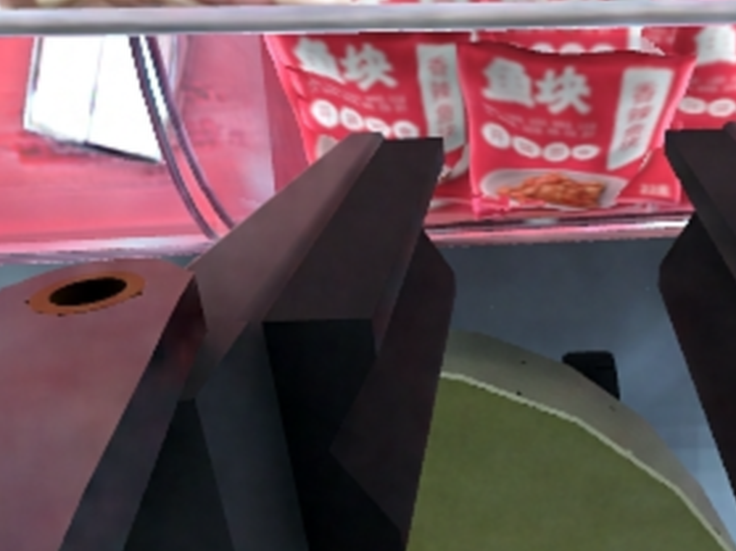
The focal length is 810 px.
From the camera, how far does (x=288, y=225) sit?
0.074 metres

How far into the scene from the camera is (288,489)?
0.061 m

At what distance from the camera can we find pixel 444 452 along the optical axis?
17.85 inches

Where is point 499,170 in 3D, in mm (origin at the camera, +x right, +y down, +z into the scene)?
(52, -40, 315)

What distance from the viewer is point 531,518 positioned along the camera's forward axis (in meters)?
0.446

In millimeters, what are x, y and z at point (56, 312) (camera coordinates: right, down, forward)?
(-16, 2, 48)

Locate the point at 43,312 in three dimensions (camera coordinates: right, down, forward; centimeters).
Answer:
(-1.7, 0.2, 4.8)

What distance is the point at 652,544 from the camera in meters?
0.432

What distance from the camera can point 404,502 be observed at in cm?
6.6

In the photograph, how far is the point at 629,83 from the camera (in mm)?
263

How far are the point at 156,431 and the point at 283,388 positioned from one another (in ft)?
0.062

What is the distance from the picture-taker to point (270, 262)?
6.6 cm

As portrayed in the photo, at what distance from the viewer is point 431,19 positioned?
10.6cm
